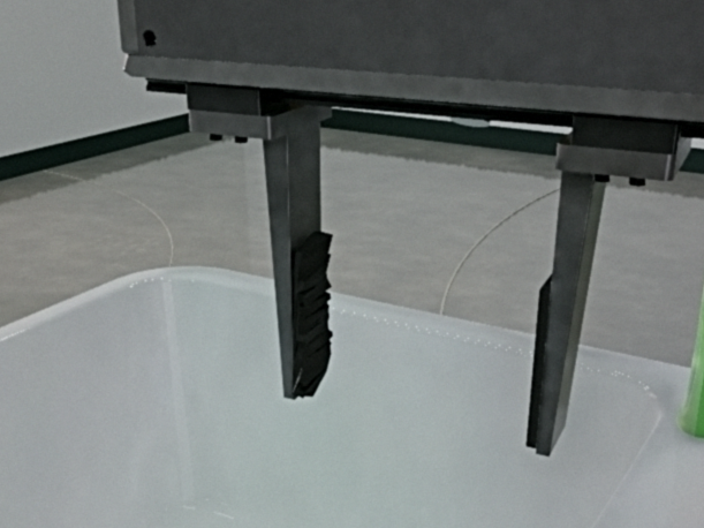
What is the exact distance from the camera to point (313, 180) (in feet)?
0.91

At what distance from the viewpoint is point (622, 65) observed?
20.4 centimetres

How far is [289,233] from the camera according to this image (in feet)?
0.88

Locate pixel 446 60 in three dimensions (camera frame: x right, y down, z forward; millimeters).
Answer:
(22, -47, 221)

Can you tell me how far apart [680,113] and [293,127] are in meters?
0.10

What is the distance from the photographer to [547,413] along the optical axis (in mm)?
250

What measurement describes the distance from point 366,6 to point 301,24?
18 millimetres

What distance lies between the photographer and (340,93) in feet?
0.80

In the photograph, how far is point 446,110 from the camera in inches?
9.18

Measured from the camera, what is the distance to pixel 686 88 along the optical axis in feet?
0.66

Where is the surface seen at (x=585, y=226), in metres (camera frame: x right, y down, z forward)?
(0.057, -0.009, 0.230)

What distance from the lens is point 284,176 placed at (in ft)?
0.86

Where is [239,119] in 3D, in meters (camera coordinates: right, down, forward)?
(-0.030, -0.038, 0.253)

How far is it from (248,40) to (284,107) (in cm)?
2.5

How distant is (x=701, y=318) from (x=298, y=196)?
1.923 ft

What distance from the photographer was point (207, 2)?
24.2 cm
